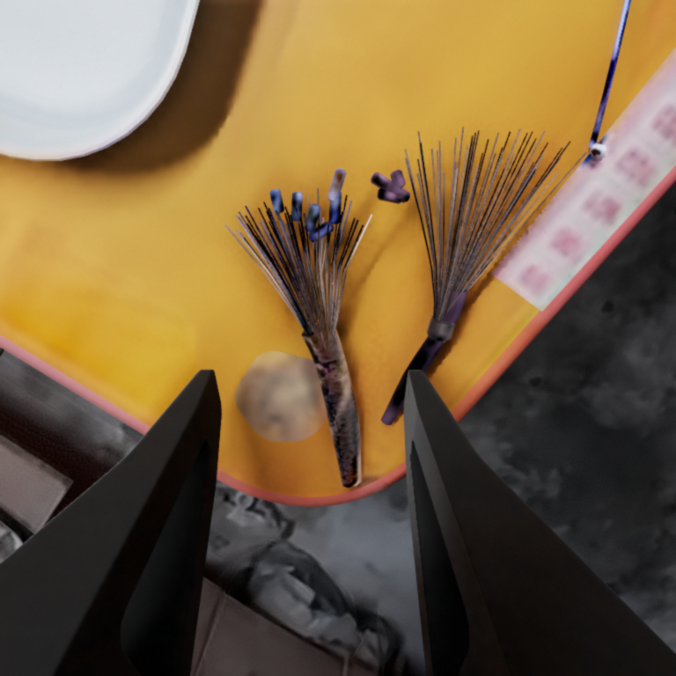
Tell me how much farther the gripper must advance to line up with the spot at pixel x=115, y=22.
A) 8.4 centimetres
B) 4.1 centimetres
B
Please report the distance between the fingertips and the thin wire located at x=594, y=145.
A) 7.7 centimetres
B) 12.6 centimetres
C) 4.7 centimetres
A
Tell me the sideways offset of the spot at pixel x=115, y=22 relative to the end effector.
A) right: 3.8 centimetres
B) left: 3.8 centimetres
B
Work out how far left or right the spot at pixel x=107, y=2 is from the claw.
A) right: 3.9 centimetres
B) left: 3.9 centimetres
B
